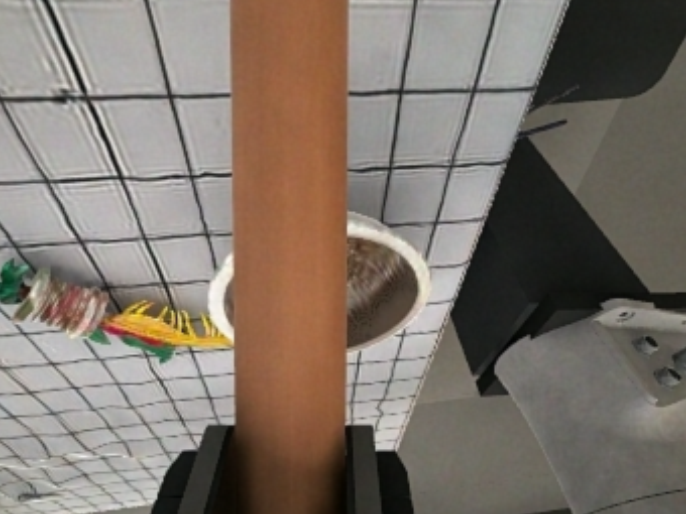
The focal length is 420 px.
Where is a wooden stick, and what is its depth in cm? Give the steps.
Location: (271, 416)
Edges: (232, 239), (347, 239)
Size in the image = 347 - 232 = 115 px
Real size: about 2.5 cm
Distance = focal length * real size / size in the image = 420 * 2.5 / 115 = 9.1 cm
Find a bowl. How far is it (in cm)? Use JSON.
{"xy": [380, 299], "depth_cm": 29.8}
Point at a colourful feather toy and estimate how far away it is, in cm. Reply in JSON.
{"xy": [55, 303], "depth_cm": 26.4}
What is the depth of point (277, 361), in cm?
8.8
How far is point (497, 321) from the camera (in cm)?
43.8
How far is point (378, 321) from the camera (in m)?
0.296
